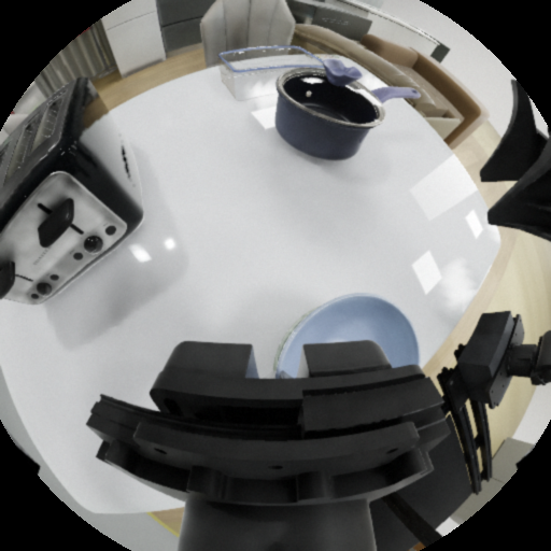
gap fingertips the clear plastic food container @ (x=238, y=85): 434 mm
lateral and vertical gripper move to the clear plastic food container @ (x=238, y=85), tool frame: Left: 69 mm and up: 328 mm
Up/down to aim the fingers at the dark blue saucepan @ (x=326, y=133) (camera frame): Up
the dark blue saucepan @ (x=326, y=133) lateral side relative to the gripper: Right
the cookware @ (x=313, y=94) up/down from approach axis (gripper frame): Up: 260 mm
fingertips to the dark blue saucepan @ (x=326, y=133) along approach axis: 187 mm
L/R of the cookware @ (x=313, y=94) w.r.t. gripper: Right
